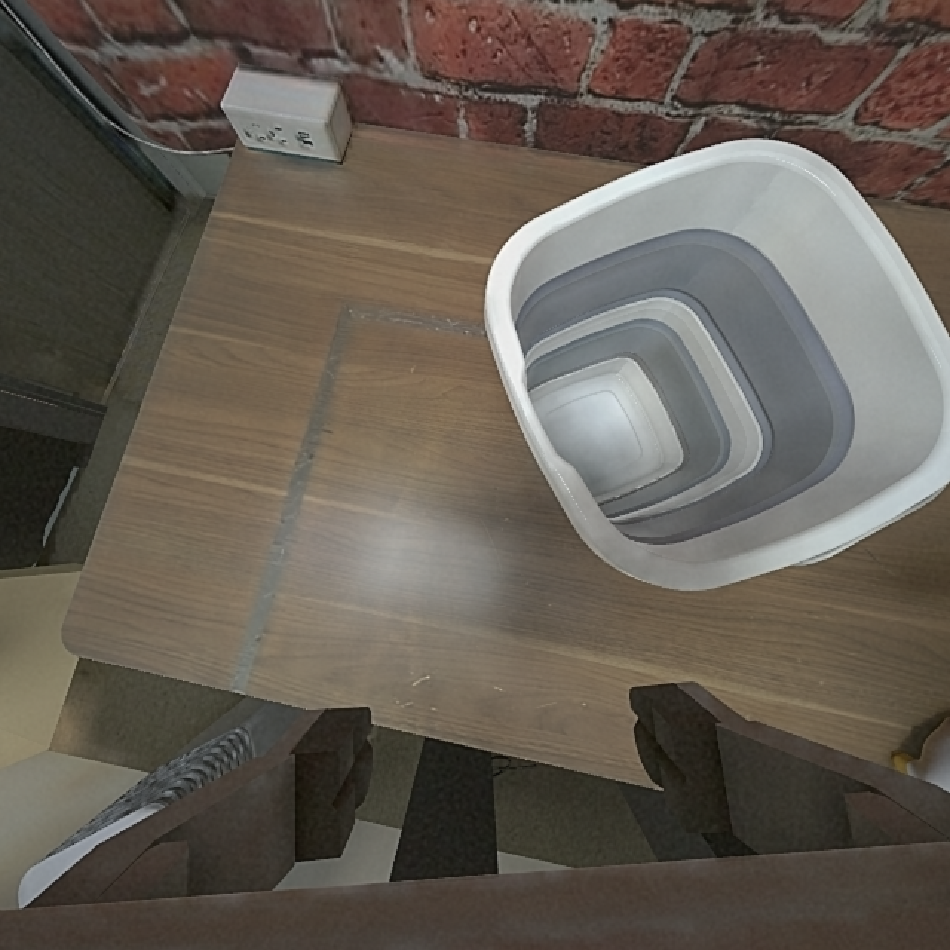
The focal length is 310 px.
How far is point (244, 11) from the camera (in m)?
0.356
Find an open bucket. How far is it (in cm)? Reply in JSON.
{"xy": [723, 324], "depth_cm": 26.2}
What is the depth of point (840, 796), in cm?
4.5
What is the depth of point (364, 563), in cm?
35.6
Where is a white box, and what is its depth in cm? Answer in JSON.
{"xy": [325, 112], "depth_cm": 38.5}
